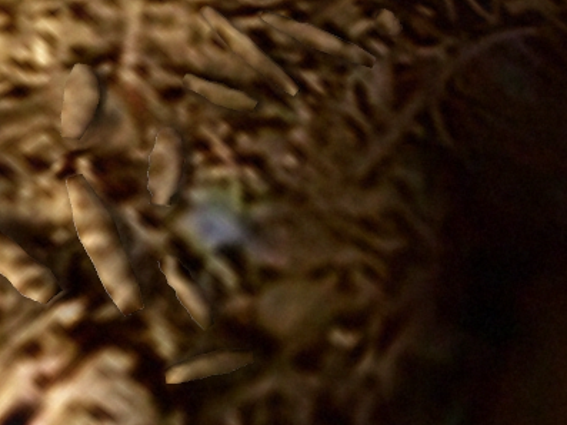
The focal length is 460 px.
front-most of the surface at [123, 411], the surface at [547, 176] - the surface at [123, 411]
direct distance the surface at [510, 305]–the surface at [547, 176] - 0.039 metres
more distant: the surface at [287, 17] or the surface at [63, 402] - the surface at [287, 17]
depth reading for the surface at [127, 217] - 0.106 metres
the surface at [123, 411] → the surface at [287, 17] length - 0.099 metres
